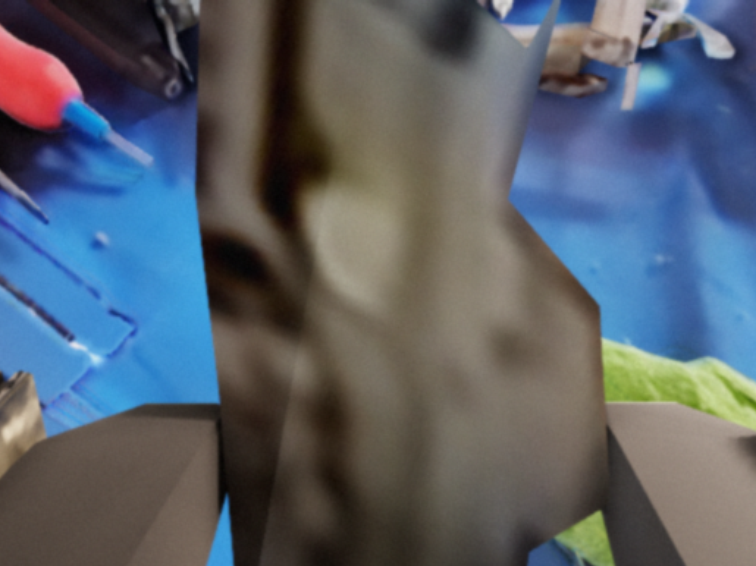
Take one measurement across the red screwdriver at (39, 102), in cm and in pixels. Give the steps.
Actual size ≈ 2.5 cm
Endpoints: (26, 124), (64, 65)
Size in pixels = √((64 − 26)² + (124 − 65)²) = 70 px
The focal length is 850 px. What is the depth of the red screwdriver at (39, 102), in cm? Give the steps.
Depth = focal length × actual size ÷ size in pixels = 850 × 2.5 ÷ 70 = 30.4 cm
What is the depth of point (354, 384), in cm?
8.6
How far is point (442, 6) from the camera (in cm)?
8.3
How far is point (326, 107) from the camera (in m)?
0.084
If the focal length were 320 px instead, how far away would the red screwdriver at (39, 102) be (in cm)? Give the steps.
Depth = focal length × actual size ÷ size in pixels = 320 × 2.5 ÷ 70 = 11.4 cm
